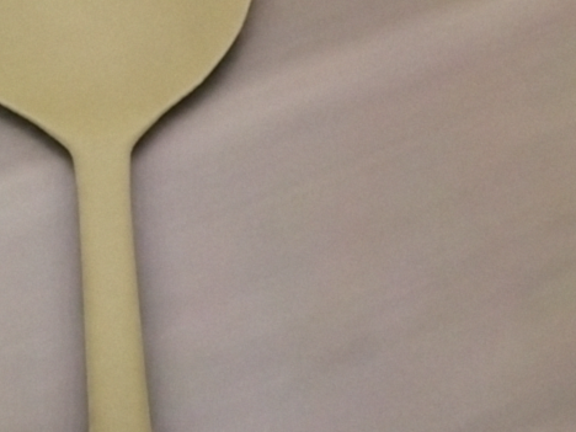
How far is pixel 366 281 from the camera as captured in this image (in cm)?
13.9

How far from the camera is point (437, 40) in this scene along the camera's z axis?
148mm

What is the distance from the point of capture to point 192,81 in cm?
13.6

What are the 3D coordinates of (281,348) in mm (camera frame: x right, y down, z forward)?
(-1, 15, 136)

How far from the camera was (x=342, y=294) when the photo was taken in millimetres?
139

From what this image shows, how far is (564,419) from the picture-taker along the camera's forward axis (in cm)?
13.8

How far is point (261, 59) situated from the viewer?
0.476ft

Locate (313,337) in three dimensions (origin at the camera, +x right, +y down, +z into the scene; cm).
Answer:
(0.3, 1.4, 13.7)

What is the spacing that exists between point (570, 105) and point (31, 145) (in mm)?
66

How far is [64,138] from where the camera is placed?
0.133 meters

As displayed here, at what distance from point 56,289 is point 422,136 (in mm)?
48

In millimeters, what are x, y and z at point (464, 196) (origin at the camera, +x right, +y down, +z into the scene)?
(21, -2, 144)

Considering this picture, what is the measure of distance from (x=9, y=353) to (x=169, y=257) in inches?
0.84

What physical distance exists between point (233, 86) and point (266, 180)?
0.041 feet

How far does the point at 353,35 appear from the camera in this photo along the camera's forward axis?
0.147 meters

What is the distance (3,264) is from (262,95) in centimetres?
3.7

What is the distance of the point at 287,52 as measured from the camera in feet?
0.478
